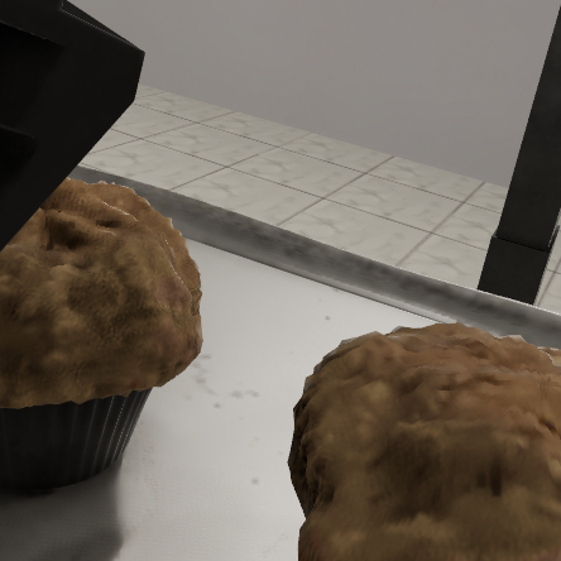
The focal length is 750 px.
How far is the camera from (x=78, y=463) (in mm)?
171

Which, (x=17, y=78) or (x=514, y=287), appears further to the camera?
(x=514, y=287)

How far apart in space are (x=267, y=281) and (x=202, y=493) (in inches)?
4.63

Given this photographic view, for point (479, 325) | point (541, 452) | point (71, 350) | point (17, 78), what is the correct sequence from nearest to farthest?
point (17, 78) < point (541, 452) < point (71, 350) < point (479, 325)

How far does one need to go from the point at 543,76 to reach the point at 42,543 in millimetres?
501

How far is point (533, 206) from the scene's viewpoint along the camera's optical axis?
584 mm

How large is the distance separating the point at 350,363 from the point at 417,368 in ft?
0.04

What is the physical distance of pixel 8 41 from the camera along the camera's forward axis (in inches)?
3.06

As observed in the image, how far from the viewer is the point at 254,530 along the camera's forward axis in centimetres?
17.2

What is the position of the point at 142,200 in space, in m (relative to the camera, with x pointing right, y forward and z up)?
(-0.034, 0.182, 0.020)

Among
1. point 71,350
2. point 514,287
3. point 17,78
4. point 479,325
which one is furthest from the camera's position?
point 514,287

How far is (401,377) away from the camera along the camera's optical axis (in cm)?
14.1

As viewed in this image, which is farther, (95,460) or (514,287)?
(514,287)

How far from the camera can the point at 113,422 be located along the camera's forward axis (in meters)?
0.17

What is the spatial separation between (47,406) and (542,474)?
0.310 feet

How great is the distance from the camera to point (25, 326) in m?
0.14

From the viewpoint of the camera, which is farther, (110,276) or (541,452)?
(110,276)

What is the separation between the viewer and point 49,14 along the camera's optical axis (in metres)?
0.07

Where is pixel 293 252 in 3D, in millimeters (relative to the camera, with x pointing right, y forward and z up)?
(5, 299, 11)

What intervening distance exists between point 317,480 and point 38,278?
65 mm

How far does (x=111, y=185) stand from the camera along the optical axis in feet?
0.59

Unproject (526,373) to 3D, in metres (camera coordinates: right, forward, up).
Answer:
(0.046, 0.144, -0.017)

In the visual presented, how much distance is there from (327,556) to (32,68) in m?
0.08
